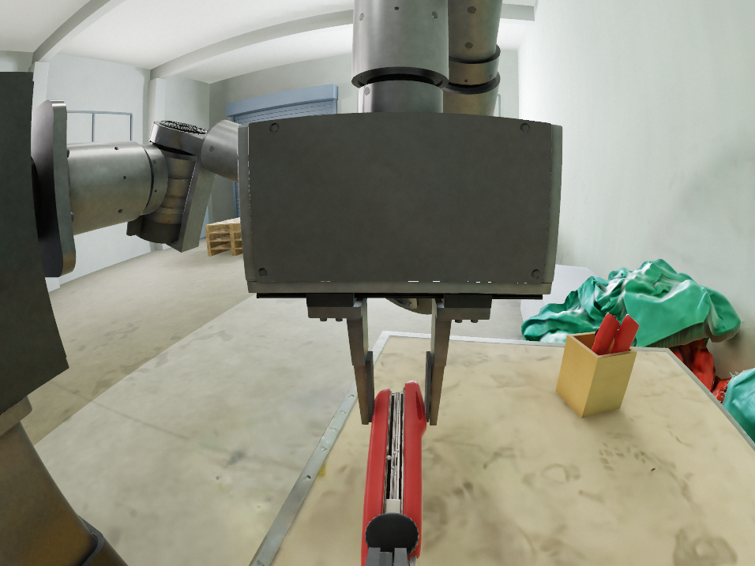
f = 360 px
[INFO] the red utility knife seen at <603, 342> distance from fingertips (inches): 17.1
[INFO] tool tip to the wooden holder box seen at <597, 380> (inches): 17.0
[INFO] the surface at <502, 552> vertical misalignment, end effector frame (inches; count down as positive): 6.4
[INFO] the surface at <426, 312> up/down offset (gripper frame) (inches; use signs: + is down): -1.6
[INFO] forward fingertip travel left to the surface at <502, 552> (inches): 5.6
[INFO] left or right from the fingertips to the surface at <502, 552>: right
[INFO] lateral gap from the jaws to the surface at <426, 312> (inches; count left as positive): -1.2
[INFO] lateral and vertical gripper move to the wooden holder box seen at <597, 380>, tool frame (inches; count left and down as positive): [-10.8, 2.4]
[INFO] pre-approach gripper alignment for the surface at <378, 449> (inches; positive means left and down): [0.3, -0.2]
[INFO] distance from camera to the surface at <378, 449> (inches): 7.0
